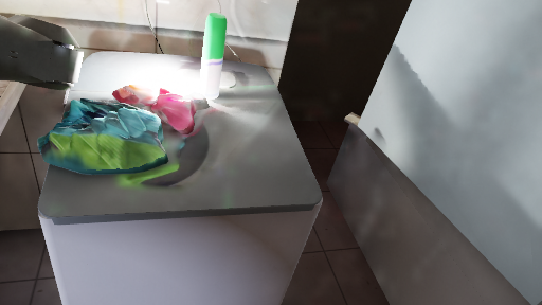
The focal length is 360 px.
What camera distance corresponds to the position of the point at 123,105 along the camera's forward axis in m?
0.91

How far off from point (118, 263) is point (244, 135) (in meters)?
0.43

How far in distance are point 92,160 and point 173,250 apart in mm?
266

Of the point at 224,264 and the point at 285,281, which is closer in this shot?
the point at 224,264

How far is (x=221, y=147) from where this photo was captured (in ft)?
3.02

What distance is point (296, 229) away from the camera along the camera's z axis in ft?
2.94

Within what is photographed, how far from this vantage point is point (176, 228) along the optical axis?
0.78 m

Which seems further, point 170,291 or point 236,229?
point 170,291

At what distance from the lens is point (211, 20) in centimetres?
90.6

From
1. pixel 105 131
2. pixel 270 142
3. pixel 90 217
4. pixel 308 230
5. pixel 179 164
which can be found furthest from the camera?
pixel 270 142

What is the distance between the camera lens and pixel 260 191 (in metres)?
0.84

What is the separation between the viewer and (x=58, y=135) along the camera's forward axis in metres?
0.76

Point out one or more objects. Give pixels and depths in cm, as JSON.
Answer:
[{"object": "orange pink cloth", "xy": [146, 96], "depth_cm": 94.4}, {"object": "teal green cloth", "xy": [119, 142], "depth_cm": 78.9}, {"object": "white green-capped bottle", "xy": [209, 74], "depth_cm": 99.5}, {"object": "pink-red cloth", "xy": [163, 108], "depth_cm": 91.5}]

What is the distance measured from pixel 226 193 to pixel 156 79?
0.41 m

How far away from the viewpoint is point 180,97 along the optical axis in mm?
967

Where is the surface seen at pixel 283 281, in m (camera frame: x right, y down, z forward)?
(0.035, 0.370, 1.038)

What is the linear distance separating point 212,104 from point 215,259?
0.44m

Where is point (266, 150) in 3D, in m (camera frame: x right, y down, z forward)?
(-0.013, -0.004, 0.950)
